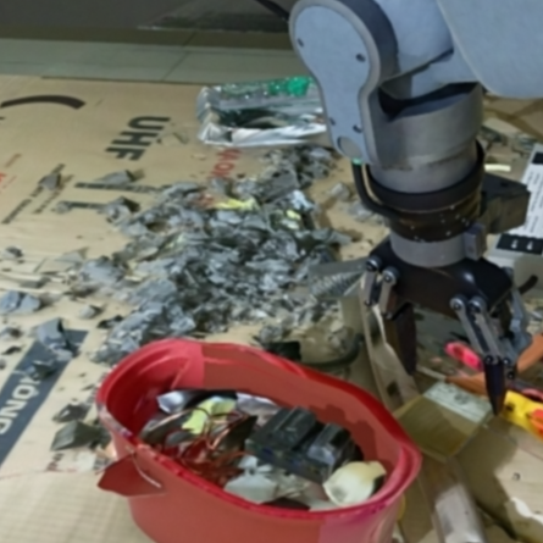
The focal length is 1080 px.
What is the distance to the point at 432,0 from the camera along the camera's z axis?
0.508m

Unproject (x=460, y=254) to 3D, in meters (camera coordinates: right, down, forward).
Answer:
(0.112, -0.010, 0.635)

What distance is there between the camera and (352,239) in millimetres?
1011

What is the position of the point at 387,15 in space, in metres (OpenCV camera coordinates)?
(0.056, -0.123, 0.508)

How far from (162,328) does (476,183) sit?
0.357 meters

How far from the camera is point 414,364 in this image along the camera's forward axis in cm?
76.1

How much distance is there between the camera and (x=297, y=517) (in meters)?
0.587

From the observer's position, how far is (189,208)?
3.473 ft

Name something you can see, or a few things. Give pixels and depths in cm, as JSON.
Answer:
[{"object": "red plastic tub", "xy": [350, 537], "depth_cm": 60.7}, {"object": "wooden handled hammer", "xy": [450, 486], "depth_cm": 68.4}]

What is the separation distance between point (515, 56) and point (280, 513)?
11.11 inches

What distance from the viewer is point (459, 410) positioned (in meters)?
0.737

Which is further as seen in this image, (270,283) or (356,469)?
(270,283)

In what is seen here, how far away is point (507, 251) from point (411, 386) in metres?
0.205

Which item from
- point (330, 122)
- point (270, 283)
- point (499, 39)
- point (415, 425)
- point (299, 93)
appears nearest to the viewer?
point (499, 39)

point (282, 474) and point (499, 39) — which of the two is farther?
point (282, 474)

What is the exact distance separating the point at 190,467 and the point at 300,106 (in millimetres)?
680

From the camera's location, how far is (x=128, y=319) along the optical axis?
35.12 inches

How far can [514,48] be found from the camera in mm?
438
